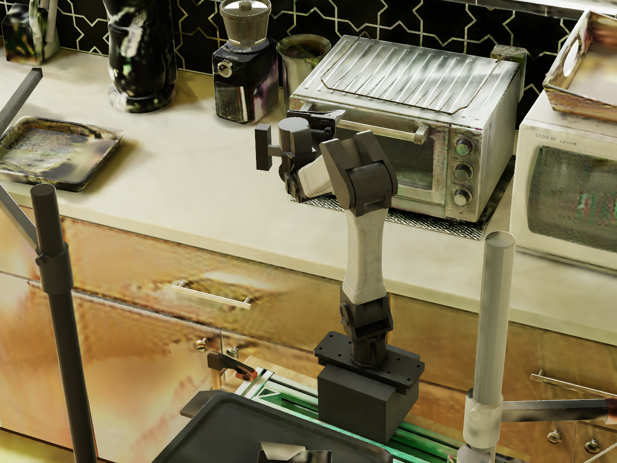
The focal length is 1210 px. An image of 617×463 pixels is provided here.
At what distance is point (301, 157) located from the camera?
225.2cm

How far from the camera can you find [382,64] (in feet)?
8.658

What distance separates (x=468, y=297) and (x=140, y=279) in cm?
77.3

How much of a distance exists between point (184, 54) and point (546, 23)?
3.153ft

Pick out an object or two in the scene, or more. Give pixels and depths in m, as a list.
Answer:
- knife block [25, 33]: 3.175 m
- dark tray [30, 145]: 2.889 m
- wooden tray [598, 58]: 2.515 m
- coffee grinder [244, 50]: 2.888 m
- tall black cylinder [146, 83]: 2.968 m

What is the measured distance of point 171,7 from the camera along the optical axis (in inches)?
121.42

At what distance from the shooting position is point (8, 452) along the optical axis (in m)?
3.358

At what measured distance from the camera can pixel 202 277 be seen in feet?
8.683

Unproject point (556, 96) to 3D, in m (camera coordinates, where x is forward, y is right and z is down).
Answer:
(2.316, 0.472, -0.258)

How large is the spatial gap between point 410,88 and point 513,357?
59.9cm

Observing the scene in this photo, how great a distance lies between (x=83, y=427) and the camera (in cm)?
204.0

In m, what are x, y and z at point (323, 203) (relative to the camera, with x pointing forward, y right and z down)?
(2.657, 0.033, -0.061)

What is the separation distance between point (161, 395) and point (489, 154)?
1001 millimetres

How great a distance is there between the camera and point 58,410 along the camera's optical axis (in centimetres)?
312.5

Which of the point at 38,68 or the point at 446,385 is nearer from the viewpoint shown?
the point at 38,68

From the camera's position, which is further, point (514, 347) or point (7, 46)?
point (7, 46)

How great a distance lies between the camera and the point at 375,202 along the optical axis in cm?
203.8

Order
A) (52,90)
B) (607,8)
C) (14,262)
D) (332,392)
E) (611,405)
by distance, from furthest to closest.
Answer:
(52,90) → (14,262) → (607,8) → (332,392) → (611,405)
